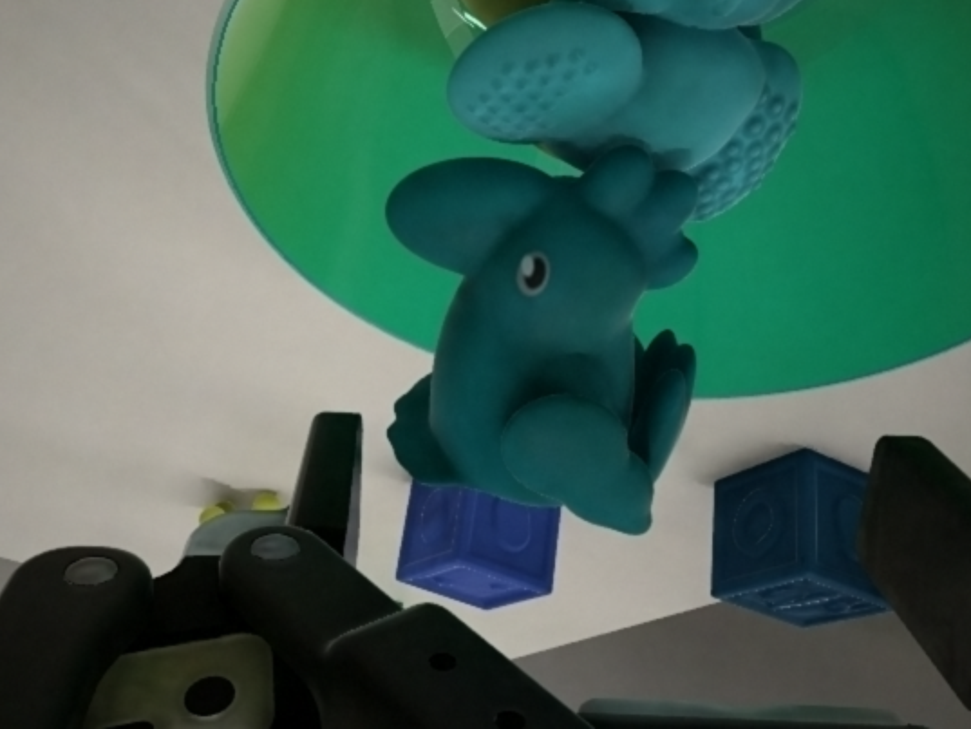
The gap from the gripper tips to the spot at column 405, row 357 is around 25 cm.
In the gripper's forward direction, the gap from the tips to the spot at column 442, row 586 measures 28 cm.
Getting the TCP in line with the spot at column 442, row 586 takes 2 cm to the left and 21 cm down.
